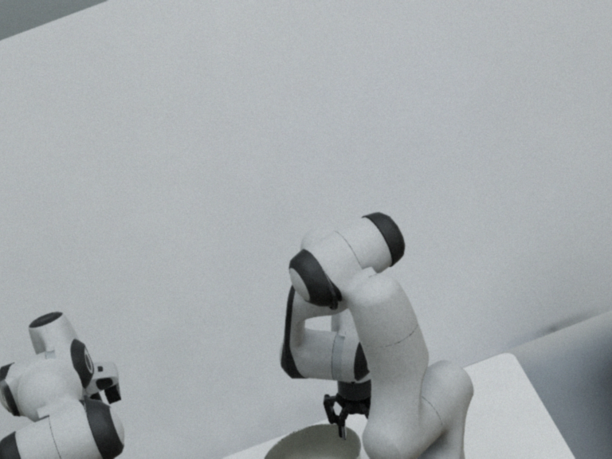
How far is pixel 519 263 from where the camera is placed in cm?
430.4

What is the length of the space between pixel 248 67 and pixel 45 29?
1.371ft

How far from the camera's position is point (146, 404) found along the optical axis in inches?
167.74

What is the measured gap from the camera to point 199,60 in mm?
3932

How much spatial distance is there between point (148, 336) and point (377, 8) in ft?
2.820

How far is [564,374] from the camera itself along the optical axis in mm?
4461

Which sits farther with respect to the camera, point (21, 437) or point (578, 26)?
point (578, 26)

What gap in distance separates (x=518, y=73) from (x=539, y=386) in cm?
77.9

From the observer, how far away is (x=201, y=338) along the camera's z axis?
4.217 meters

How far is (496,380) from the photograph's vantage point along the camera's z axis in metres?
4.298

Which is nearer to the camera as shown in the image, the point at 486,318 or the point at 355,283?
the point at 355,283

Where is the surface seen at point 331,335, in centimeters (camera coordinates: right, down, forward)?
(4.9, 20.8, 384.0)

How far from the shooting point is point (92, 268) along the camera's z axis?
160.91 inches

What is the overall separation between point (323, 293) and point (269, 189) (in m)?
0.674

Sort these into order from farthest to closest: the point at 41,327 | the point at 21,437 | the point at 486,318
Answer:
the point at 486,318
the point at 41,327
the point at 21,437

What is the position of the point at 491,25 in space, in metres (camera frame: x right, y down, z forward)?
(0.381, -0.421, 4.035)

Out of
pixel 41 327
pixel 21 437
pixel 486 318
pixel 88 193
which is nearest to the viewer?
pixel 21 437

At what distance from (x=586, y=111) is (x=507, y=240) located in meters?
0.333

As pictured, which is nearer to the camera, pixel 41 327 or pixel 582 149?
pixel 41 327

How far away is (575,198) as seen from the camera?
4.262m

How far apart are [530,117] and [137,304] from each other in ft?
3.022

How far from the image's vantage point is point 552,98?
13.585 feet

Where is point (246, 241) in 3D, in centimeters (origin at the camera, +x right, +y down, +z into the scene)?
(-12.5, 2.6, 413.7)
